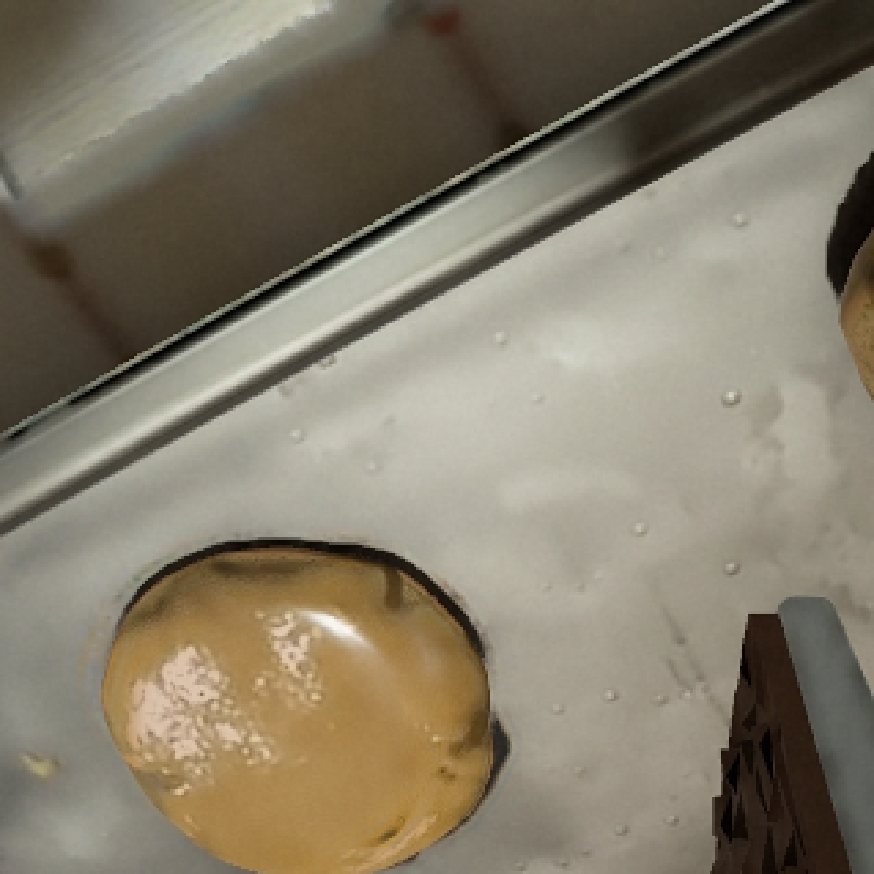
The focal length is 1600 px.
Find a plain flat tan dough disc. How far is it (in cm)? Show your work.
Position in the image: (332, 667)
Opposite edges: (104, 715), (489, 715)
Span in pixels = 489 - 104 = 385 px
Real span: about 6.1 cm
Depth = focal length * real span / span in pixels = 1600 * 6.1 / 385 = 25.4 cm
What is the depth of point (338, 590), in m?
0.242
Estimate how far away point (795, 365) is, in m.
0.233
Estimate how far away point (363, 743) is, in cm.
25.3
